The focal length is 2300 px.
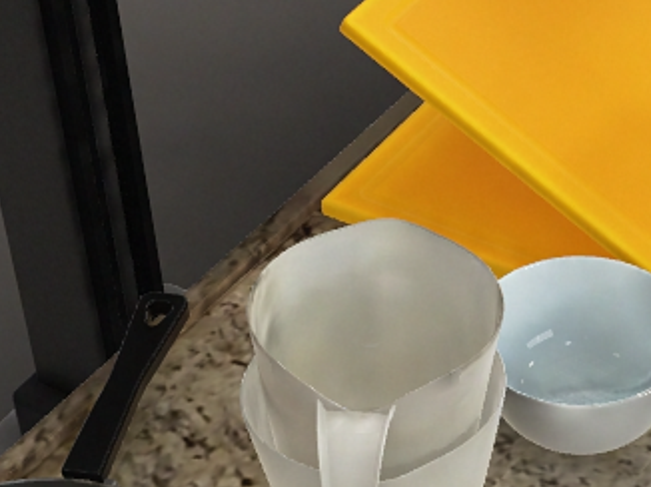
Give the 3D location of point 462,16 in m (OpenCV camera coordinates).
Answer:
(0.084, -0.140, 1.419)

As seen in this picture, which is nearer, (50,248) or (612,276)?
(612,276)

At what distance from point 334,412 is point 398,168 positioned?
385 mm

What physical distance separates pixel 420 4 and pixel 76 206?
80.2 cm

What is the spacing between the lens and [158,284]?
228.4cm

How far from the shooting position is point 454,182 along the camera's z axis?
1.502 metres

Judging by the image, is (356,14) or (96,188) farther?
(96,188)

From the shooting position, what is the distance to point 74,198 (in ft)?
7.037

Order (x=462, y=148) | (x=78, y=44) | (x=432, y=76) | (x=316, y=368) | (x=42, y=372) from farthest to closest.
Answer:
1. (x=42, y=372)
2. (x=78, y=44)
3. (x=462, y=148)
4. (x=432, y=76)
5. (x=316, y=368)

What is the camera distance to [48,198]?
2155mm

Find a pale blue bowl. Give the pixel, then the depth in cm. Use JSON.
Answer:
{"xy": [562, 342], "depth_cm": 136.7}

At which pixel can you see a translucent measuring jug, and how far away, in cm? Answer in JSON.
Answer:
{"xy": [324, 304], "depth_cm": 126.7}

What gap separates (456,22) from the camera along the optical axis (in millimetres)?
1415

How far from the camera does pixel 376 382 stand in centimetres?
129.4

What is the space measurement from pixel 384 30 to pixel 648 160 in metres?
0.180

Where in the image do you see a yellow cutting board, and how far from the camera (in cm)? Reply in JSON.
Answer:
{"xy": [566, 50], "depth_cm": 143.3}

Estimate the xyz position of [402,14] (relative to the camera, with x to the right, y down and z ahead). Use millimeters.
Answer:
(47, -139, 1404)

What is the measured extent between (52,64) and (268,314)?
0.864m

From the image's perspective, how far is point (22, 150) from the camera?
7.004 feet

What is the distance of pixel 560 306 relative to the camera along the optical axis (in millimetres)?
1362
